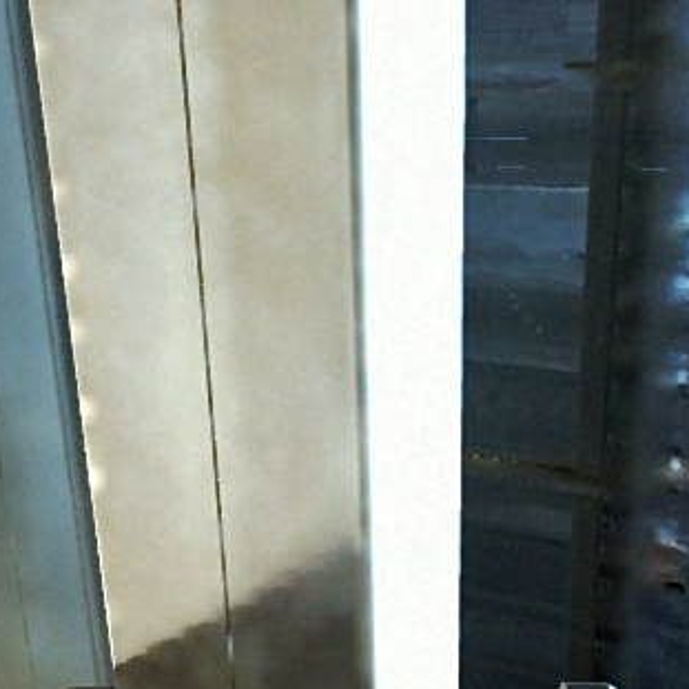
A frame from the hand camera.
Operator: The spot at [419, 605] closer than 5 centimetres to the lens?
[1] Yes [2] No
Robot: [2]
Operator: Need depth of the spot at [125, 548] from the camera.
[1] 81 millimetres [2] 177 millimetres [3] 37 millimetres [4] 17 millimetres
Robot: [1]
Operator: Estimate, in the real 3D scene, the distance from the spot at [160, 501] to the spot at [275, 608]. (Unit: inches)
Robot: 0.6 inches
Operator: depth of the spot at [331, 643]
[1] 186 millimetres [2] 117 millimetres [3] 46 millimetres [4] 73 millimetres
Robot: [4]
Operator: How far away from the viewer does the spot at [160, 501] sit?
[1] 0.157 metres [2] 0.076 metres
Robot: [2]
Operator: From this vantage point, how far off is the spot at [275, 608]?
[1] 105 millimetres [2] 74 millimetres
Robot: [2]
